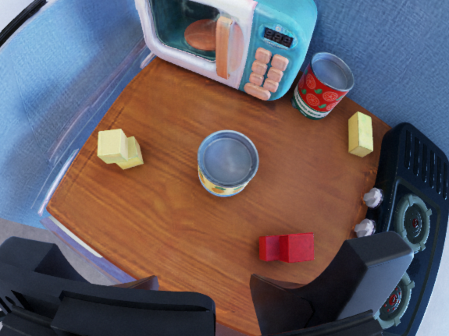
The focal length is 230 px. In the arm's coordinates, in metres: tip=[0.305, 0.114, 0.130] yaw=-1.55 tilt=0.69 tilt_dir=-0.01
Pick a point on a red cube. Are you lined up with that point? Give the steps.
Red cube: pixel (292, 243)
Where the gripper would land if lowered vertically: (202, 261)
Error right in the image ≈ 0.090 m
Error up in the image ≈ 0.018 m
Image right, in the arm's axes = (cos(yaw), sin(yaw)) = (cos(-1.55), sin(-1.55)) = (0.021, -1.000)
Image up, in the arm's axes = (-sin(yaw), cos(yaw)) = (1.000, 0.021)
Move = error right * image right + error up * image up = 0.090 * (0.021, -1.000) + 0.018 * (1.000, 0.021) = (0.020, -0.090) m
New position = tip + move = (0.305, 0.114) + (0.020, -0.090) = (0.325, 0.024) m
Length of the move = sqrt(0.020^2 + (-0.090)^2) = 0.092 m
Lined up (within 0.02 m)? 0.092 >= 0.02, so no
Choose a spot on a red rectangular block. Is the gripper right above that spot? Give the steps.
Red rectangular block: pixel (265, 253)
Where the gripper would land if lowered vertically: (202, 261)
Error right in the image ≈ 0.069 m
Error up in the image ≈ 0.008 m
Image right, in the arm's axes = (cos(yaw), sin(yaw)) = (cos(-1.55), sin(-1.55)) = (0.021, -1.000)
Image up, in the arm's axes = (-sin(yaw), cos(yaw)) = (1.000, 0.021)
Move = error right * image right + error up * image up = 0.069 * (0.021, -1.000) + 0.008 * (1.000, 0.021) = (0.009, -0.069) m
New position = tip + move = (0.305, 0.114) + (0.009, -0.069) = (0.314, 0.045) m
Length of the move = sqrt(0.009^2 + (-0.069)^2) = 0.070 m
Lined up (within 0.02 m)? 0.070 >= 0.02, so no
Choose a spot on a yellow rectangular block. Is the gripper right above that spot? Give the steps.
Yellow rectangular block: pixel (358, 142)
Where the gripper would land if lowered vertically: (202, 261)
Error right in the image ≈ 0.227 m
Error up in the image ≈ 0.142 m
Image right, in the arm's axes = (cos(yaw), sin(yaw)) = (cos(-1.55), sin(-1.55)) = (0.021, -1.000)
Image up, in the arm's axes = (-sin(yaw), cos(yaw)) = (1.000, 0.021)
Move = error right * image right + error up * image up = 0.227 * (0.021, -1.000) + 0.142 * (1.000, 0.021) = (0.147, -0.224) m
New position = tip + move = (0.305, 0.114) + (0.147, -0.224) = (0.452, -0.110) m
Length of the move = sqrt(0.147^2 + (-0.224)^2) = 0.268 m
Lined up (within 0.02 m)? 0.268 >= 0.02, so no
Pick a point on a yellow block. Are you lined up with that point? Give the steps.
Yellow block: pixel (112, 143)
Where the gripper would land if lowered vertically: (202, 261)
Error right in the image ≈ -0.098 m
Error up in the image ≈ 0.130 m
Image right, in the arm's axes = (cos(yaw), sin(yaw)) = (cos(-1.55), sin(-1.55)) = (0.021, -1.000)
Image up, in the arm's axes = (-sin(yaw), cos(yaw)) = (1.000, 0.021)
Move = error right * image right + error up * image up = -0.098 * (0.021, -1.000) + 0.130 * (1.000, 0.021) = (0.128, 0.101) m
New position = tip + move = (0.305, 0.114) + (0.128, 0.101) = (0.433, 0.215) m
Length of the move = sqrt(0.128^2 + 0.101^2) = 0.163 m
Lined up (within 0.02 m)? 0.163 >= 0.02, so no
